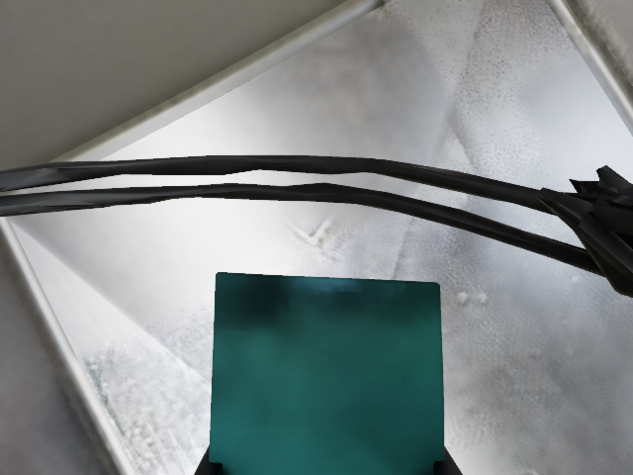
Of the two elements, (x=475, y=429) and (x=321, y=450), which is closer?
(x=321, y=450)

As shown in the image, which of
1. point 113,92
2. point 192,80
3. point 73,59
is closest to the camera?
point 73,59

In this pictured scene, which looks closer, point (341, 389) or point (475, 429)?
point (341, 389)

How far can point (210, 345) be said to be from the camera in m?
0.26

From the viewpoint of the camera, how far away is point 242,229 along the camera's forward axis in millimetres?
268

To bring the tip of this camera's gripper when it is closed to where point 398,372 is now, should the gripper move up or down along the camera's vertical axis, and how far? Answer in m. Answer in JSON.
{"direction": "up", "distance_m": 0.035}

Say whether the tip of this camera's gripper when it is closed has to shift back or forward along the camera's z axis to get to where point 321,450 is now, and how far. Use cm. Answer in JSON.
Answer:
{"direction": "back", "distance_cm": 2.6}

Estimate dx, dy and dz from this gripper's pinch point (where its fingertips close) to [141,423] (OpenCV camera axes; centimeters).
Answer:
(-11.1, 3.7, 10.6)

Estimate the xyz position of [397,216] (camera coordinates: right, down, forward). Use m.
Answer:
(0.052, -0.014, 0.268)

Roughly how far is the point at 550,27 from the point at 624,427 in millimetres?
253

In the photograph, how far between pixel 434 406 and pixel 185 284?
183mm

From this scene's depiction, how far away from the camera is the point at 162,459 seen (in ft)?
0.84

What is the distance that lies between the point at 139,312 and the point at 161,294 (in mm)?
18

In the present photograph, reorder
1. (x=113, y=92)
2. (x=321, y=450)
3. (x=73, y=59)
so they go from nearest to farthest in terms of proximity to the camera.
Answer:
1. (x=321, y=450)
2. (x=73, y=59)
3. (x=113, y=92)

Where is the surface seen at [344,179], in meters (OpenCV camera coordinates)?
(0.018, -0.037, 0.269)

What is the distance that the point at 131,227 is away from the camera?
0.879 ft

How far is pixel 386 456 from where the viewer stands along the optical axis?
0.13m

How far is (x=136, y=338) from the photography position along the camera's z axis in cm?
26.4

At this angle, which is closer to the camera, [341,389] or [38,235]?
[341,389]

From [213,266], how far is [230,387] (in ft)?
0.48

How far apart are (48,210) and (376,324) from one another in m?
0.10

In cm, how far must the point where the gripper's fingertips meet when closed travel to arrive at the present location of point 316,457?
2.8

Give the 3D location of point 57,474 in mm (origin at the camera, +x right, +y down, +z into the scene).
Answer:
(-133, 121, 215)

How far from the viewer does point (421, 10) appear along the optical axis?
0.27 metres

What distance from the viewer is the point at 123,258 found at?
0.27 metres

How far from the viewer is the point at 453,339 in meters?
0.26

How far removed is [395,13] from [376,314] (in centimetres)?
22.3
